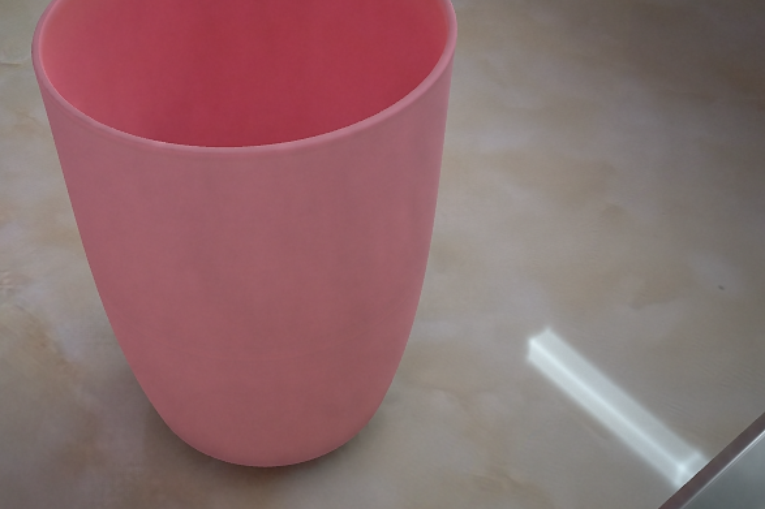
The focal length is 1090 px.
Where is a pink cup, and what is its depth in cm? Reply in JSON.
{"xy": [205, 108], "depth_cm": 25.8}
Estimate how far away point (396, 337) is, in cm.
22.8
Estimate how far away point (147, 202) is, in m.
0.19
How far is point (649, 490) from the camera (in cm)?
24.1
